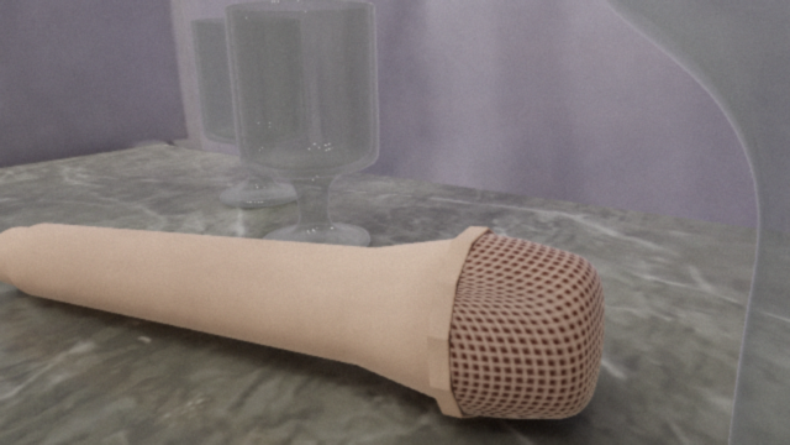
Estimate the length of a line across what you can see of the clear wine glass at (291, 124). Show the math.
Actual span ≈ 6.5 cm
Opposite edges: (234, 126), (378, 121)
Span in pixels = √((378 − 234)² + (126 − 121)²) = 144 px
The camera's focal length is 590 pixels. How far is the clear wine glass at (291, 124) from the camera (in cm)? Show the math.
Depth = focal length × actual span / span in pixels = 590 × 6.5 / 144 = 26.6 cm
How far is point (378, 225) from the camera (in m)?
0.330
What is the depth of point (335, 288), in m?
0.157
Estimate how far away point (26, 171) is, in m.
0.516
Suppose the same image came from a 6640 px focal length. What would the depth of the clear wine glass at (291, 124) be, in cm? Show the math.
Depth = focal length × actual span / span in pixels = 6640 × 6.5 / 144 = 299.7 cm
